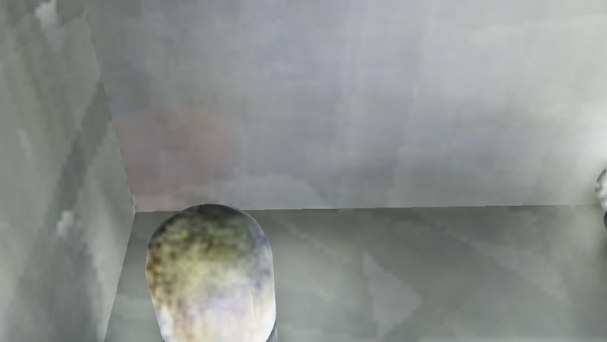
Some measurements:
distance from camera to the point at (64, 56)?
About 7.5 inches from the camera.
What's the z-distance of the point at (251, 300) from the camera?
Roughly 6.5 inches from the viewpoint.
Tell me: the point at (417, 199) or the point at (604, 40), which is nearer the camera?
Pretty sure it's the point at (604, 40).
